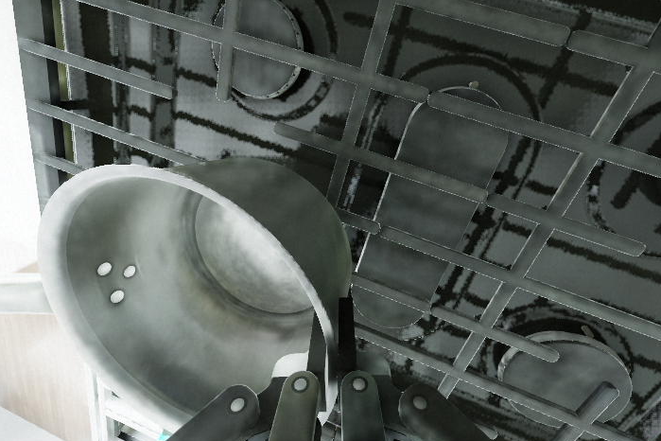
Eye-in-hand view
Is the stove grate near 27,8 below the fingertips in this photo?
no
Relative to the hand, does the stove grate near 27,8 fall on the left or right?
left
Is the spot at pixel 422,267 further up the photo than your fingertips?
yes
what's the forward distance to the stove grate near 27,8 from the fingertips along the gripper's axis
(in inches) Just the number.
6.5
